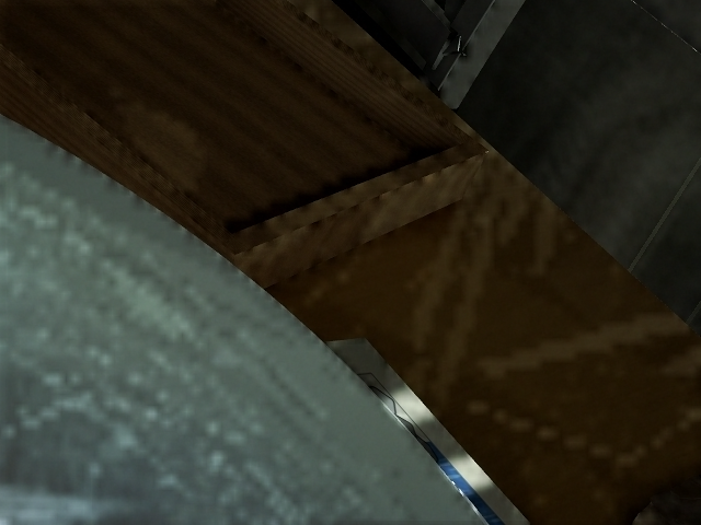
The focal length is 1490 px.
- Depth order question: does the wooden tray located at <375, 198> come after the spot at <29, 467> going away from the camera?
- yes
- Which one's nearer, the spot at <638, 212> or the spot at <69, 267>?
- the spot at <69, 267>
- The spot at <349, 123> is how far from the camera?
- around 60.7 centimeters
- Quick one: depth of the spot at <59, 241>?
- around 20.8 centimeters
